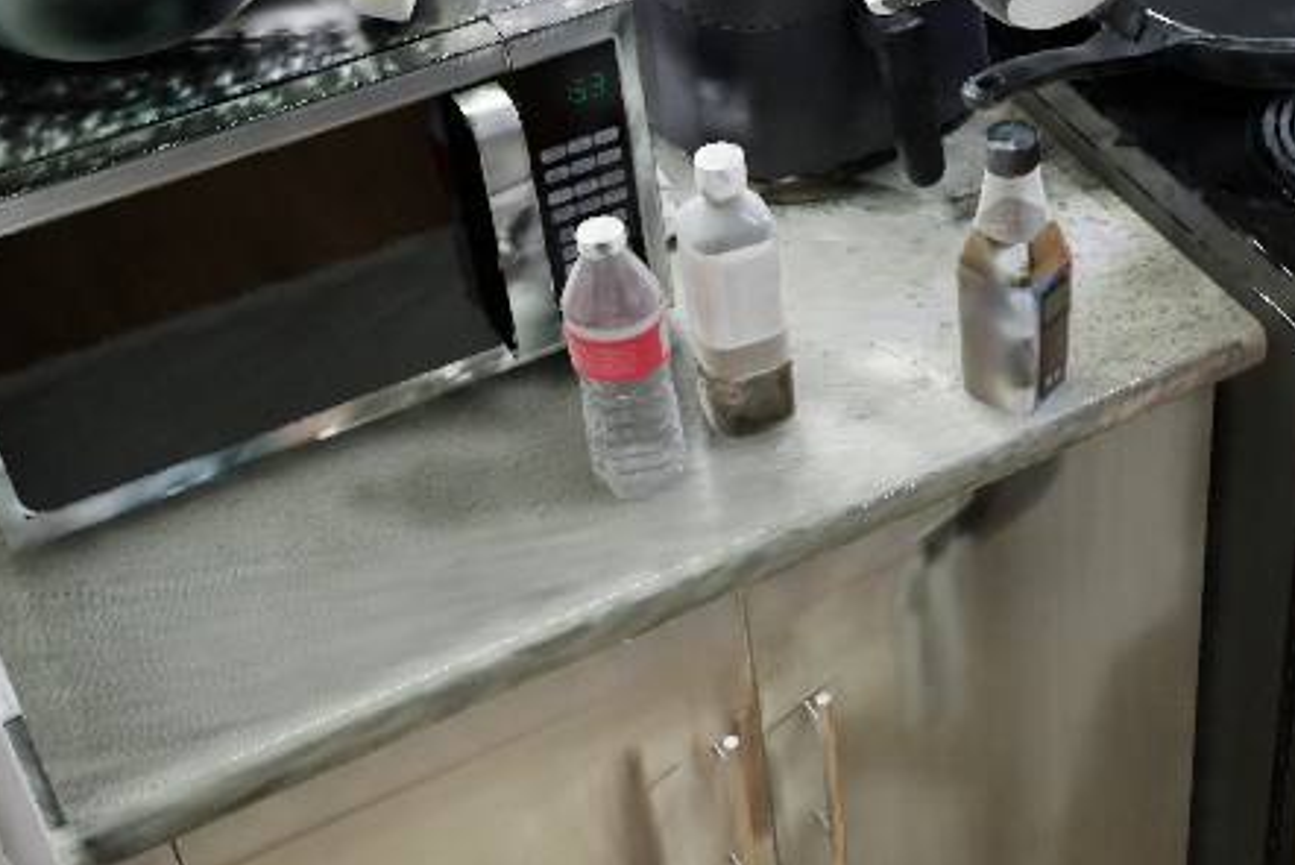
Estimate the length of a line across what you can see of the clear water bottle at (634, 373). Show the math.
Actual size ≈ 5.7 cm
Edges: (580, 384), (667, 367)
Size in pixels = sqrt((667 - 580)^2 + (384 - 367)^2) = 89 px
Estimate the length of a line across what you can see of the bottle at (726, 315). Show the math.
Actual size ≈ 6.6 cm
Edges: (688, 321), (787, 307)
Size in pixels = sqrt((787 - 688)^2 + (321 - 307)^2) = 100 px
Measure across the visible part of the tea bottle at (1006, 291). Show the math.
Actual size ≈ 7.9 cm
Edges: (955, 291), (1072, 291)
Size in pixels = 1072 - 955 = 117 px
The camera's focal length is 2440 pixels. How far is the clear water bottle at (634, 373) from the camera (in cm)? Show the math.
Distance from the camera = focal length * actual size / size in pixels = 2440 * 5.7 / 89 = 156.3 cm
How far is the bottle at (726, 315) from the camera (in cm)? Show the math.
Distance from the camera = focal length * actual size / size in pixels = 2440 * 6.6 / 100 = 161.0 cm
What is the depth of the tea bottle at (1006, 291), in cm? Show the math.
Distance from the camera = focal length * actual size / size in pixels = 2440 * 7.9 / 117 = 164.8 cm
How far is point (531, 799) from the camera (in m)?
1.697
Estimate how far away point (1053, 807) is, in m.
2.063
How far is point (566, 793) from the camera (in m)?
1.713
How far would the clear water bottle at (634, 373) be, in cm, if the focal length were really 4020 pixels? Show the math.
Distance from the camera = focal length * actual size / size in pixels = 4020 * 5.7 / 89 = 257.5 cm
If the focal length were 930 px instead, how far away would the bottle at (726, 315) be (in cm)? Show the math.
Distance from the camera = focal length * actual size / size in pixels = 930 * 6.6 / 100 = 61.4 cm
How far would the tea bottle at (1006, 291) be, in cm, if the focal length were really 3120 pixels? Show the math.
Distance from the camera = focal length * actual size / size in pixels = 3120 * 7.9 / 117 = 210.7 cm
